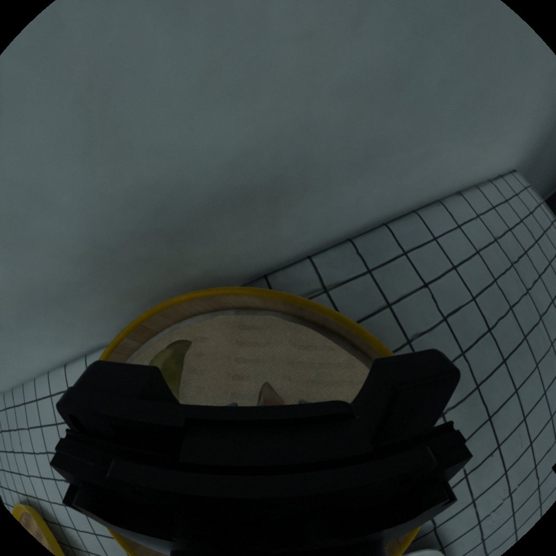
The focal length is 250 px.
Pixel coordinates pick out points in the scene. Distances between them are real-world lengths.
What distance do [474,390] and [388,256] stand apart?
163 millimetres

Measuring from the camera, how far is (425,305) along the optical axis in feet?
0.673

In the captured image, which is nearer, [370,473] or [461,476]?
[370,473]

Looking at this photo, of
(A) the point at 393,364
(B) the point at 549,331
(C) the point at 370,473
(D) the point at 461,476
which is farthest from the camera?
(B) the point at 549,331

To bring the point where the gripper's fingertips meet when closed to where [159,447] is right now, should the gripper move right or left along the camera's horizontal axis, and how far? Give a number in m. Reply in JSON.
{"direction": "left", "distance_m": 0.017}

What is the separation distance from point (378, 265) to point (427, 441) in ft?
0.695

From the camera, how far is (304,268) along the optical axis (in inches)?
9.15

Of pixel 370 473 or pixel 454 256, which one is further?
pixel 454 256

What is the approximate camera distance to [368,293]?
218 millimetres

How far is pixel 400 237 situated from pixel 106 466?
0.903 feet

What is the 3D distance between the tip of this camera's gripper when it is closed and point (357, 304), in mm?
122

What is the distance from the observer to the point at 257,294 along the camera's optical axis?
0.150m

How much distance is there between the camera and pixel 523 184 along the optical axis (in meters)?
0.255

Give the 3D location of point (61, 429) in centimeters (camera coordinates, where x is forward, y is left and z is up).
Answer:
(18.1, 27.5, -19.2)

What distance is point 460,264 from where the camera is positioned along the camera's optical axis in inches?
8.53

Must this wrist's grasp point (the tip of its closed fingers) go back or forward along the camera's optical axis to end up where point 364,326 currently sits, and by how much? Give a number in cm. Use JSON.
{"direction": "forward", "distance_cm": 6.2}

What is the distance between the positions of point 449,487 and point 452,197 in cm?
33.0

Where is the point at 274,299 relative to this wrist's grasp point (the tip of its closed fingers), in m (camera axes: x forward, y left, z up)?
(0.013, -0.004, 0.069)

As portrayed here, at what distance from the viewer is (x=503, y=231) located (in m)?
0.226

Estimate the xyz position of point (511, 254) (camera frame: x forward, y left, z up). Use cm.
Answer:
(21.1, -29.7, 3.0)

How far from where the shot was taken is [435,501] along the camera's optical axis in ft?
0.071

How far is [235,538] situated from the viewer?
0.023 m

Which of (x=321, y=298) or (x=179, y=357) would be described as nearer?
(x=179, y=357)

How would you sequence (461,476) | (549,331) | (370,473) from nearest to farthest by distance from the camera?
(370,473), (461,476), (549,331)

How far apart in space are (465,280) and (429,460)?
25.8 cm

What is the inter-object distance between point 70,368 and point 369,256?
14.63 inches

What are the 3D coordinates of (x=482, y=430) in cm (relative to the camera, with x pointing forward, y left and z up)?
(14.4, -19.6, -14.6)
